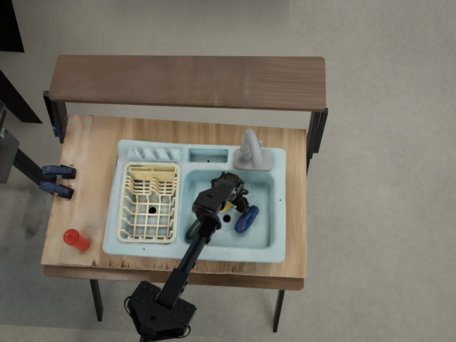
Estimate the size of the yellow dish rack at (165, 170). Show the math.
Actual size ≈ 18.4 cm
Edges: (146, 242), (150, 162)
Size in pixels = √((150 - 146)² + (242 - 162)²) = 80 px
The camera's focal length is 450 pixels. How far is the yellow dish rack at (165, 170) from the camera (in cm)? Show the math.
Distance from the camera = focal length × actual size / size in pixels = 450 × 18.4 / 80 = 103.5 cm
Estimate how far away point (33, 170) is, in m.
1.587
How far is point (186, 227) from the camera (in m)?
1.043
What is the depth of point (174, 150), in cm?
103.0
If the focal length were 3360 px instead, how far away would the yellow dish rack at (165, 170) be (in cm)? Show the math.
Distance from the camera = focal length × actual size / size in pixels = 3360 × 18.4 / 80 = 772.8 cm
